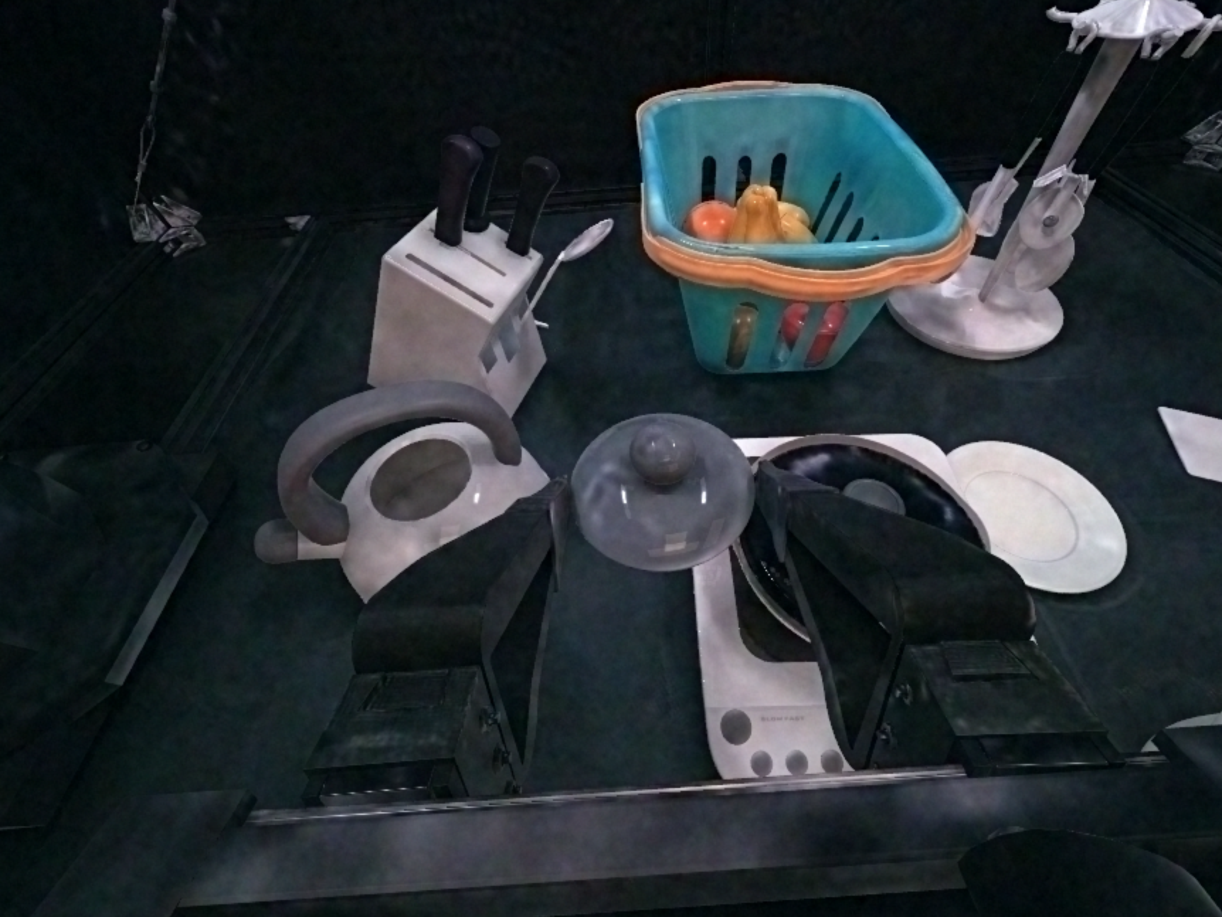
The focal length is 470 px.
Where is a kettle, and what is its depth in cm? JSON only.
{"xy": [448, 499], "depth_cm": 30.7}
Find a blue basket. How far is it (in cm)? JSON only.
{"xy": [832, 133], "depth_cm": 39.7}
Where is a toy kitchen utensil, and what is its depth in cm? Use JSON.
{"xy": [1061, 218], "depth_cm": 31.3}
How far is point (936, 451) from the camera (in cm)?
28.1
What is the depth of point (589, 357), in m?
0.389
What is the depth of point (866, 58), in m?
0.469
